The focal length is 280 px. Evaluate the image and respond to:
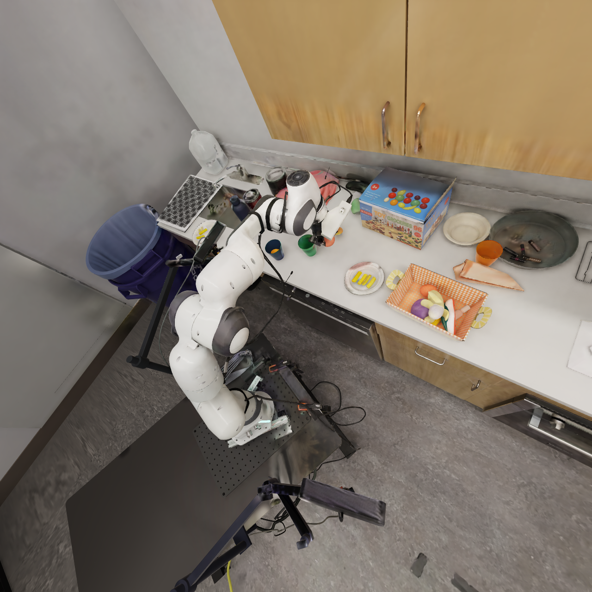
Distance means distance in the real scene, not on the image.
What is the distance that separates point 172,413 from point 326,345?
1069mm

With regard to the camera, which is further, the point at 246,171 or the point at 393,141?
the point at 246,171

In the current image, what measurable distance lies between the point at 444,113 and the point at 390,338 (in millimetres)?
841

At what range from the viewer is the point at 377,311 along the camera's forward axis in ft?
3.606

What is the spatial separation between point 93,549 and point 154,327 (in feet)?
3.250

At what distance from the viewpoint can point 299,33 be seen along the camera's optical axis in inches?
23.91

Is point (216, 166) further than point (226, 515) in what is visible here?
Yes

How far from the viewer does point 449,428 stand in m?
1.589

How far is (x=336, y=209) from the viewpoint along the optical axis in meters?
0.924

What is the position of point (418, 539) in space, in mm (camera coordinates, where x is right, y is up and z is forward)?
(621, -1232, 1436)

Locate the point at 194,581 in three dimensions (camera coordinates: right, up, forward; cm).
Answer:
(-25.9, -72.7, 72.3)

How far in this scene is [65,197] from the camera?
1.935 m

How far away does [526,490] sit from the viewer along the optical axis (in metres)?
1.387

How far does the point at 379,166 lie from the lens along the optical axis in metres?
1.272

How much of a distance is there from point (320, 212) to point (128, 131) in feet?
6.584

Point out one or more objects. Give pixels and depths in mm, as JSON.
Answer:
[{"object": "blue play food box", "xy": [390, 206], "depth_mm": 1069}, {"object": "checker board", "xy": [189, 207], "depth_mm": 1739}, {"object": "oven door", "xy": [547, 436], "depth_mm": 1191}, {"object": "dark pan", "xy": [551, 231], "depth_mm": 1016}, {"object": "dark cylinder", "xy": [269, 175], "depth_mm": 1517}]

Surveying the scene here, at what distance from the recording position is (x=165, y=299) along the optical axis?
115.7 cm

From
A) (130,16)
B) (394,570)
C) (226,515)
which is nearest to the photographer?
(226,515)
